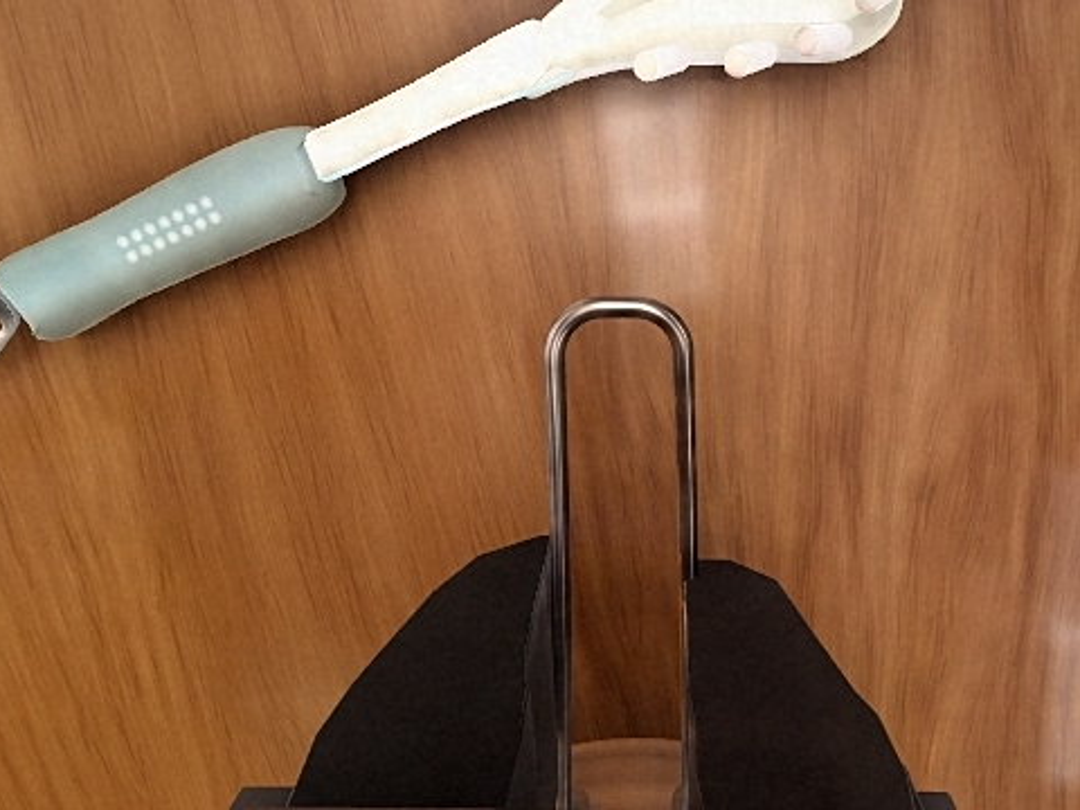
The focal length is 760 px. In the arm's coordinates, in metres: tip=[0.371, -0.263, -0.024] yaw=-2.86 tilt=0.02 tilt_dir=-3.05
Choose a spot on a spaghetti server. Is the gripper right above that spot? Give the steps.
Spaghetti server: at (203, 210)
Going straight down, the gripper lands at: (631, 474)
Gap right in the image ~ -0.065 m
Gap up in the image ~ 0.050 m
Image right, in the arm's axes = (cos(yaw), sin(yaw)) = (cos(-2.86), sin(-2.86)) = (-0.961, -0.278)
Image up, in the arm's axes = (-sin(yaw), cos(yaw)) = (0.278, -0.961)
Move = gap right * image right + gap up * image up = -0.065 * (-0.961, -0.278) + 0.050 * (0.278, -0.961) = (0.076, -0.030) m
New position = tip + move = (0.371, -0.263) + (0.076, -0.030) = (0.447, -0.293) m
Distance to move = sqrt(0.076**2 + (-0.030)**2) = 0.082 m
Lined up (within 0.02 m)? 0.082 >= 0.02, so no
